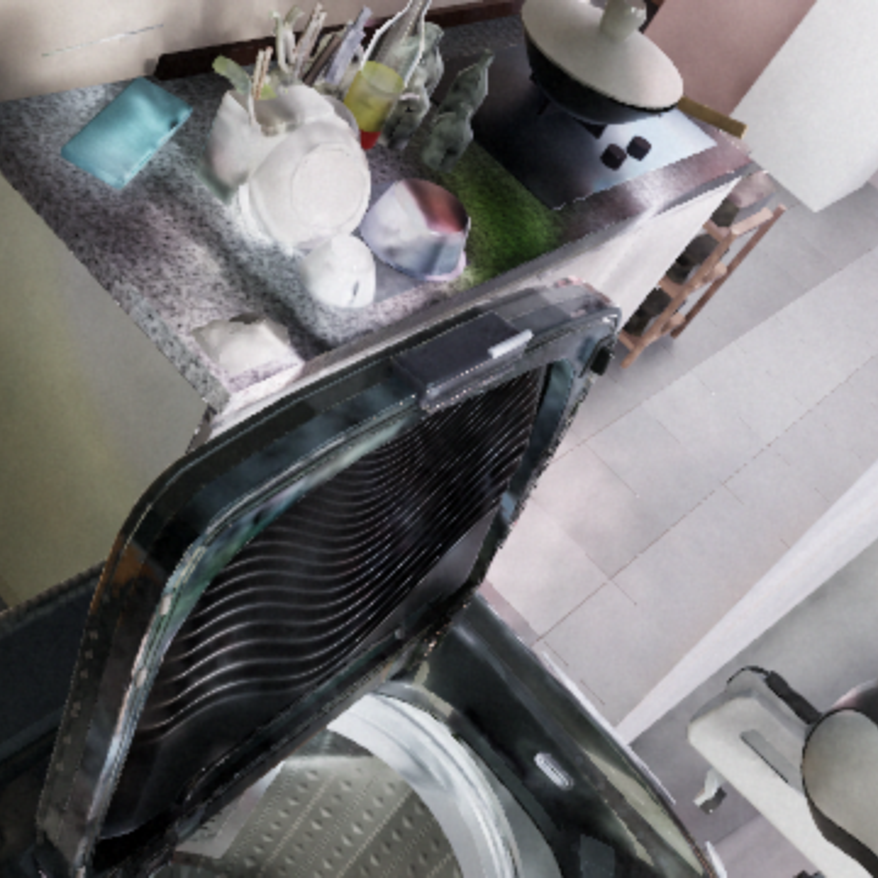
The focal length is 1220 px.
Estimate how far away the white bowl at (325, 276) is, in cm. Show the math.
Physical size ~ 11.3 cm
Opposite edges: (317, 247), (372, 303)
Size in pixels = sqrt((372 - 317)**2 + (303 - 247)**2) = 78 px
Depth = focal length * physical size / size in pixels = 1220 * 11.3 / 78 = 176.7 cm
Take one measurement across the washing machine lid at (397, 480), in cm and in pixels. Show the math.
Physical size ~ 54.2 cm
Opposite edges: (51, 760), (616, 304)
Size in pixels = sqrt((616 - 51)**2 + (760 - 304)**2) = 726 px
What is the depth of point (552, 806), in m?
1.25
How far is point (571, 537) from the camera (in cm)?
282.1
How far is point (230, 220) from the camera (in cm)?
176.6
